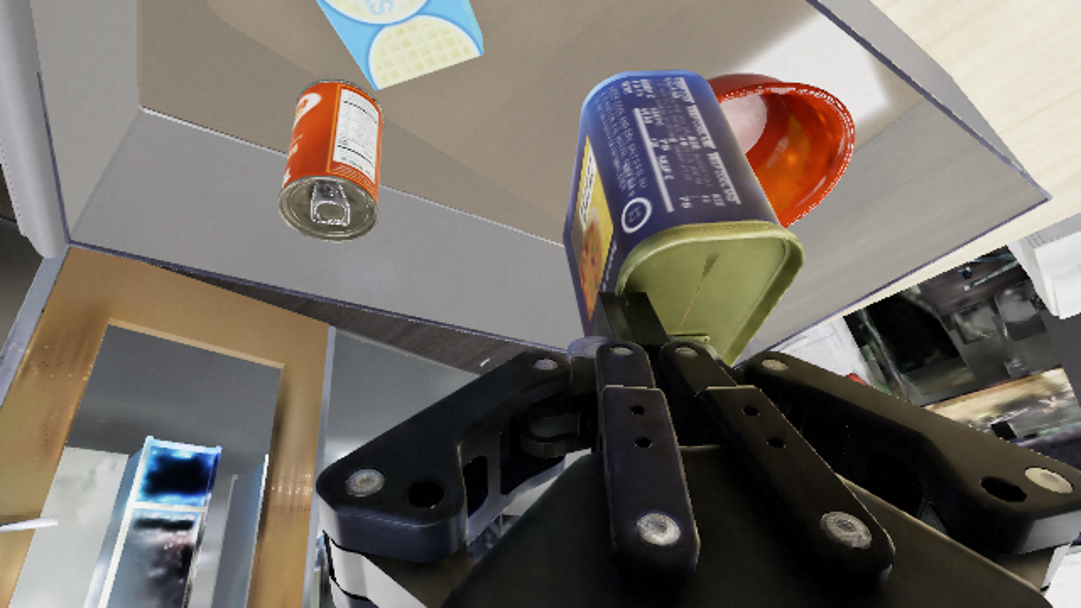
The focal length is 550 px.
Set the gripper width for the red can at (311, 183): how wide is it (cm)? roughly 5.0 cm
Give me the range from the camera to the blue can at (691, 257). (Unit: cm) roughly 15.8 cm
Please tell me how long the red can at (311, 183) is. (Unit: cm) roughly 9.8 cm
